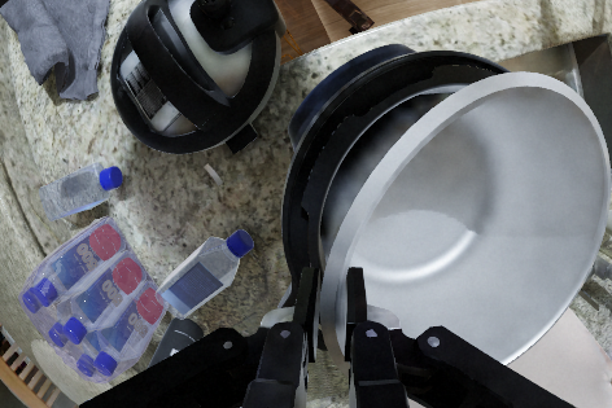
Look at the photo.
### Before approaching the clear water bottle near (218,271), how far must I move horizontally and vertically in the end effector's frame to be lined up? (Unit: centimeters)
left: 14.3 / down: 11.3

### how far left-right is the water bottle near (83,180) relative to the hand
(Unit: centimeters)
left: 33.6

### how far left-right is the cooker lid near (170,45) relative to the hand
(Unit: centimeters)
left: 16.8

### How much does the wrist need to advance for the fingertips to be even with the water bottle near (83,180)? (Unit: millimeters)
151

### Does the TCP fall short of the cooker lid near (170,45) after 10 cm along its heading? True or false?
True.

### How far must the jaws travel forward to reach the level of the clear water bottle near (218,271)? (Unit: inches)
6.5

